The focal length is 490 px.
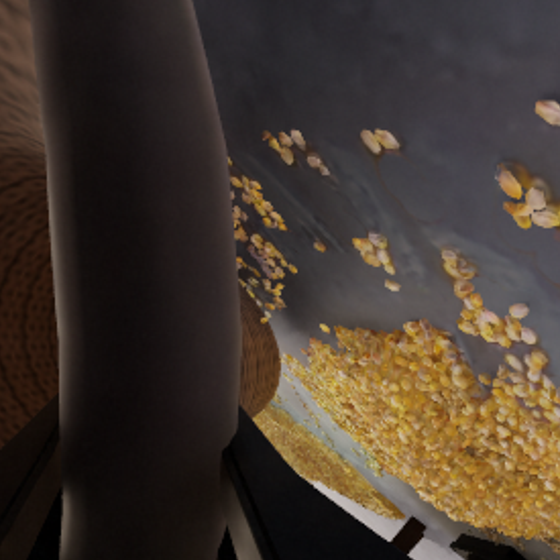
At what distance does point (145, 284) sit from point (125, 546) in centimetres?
3.9

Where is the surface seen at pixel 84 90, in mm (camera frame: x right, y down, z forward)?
(-25, -25, 58)

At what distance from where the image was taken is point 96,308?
6.0 centimetres

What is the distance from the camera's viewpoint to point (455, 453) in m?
0.36

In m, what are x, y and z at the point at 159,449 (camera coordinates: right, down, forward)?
(-0.015, 0.023, 0.063)

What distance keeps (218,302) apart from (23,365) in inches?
20.55

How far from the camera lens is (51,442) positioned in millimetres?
67

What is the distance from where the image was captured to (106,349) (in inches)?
2.37

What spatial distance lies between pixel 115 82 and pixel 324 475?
3.998ft

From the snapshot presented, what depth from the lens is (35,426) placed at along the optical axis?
2.84 inches

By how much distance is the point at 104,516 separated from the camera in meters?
0.06

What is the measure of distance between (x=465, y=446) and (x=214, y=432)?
336mm

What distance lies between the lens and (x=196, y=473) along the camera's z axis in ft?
0.22

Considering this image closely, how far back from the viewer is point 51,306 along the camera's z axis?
535mm

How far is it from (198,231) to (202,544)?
0.162 ft

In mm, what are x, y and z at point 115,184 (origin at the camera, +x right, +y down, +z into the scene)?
(-21, -12, 59)

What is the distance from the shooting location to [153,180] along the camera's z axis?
0.06m
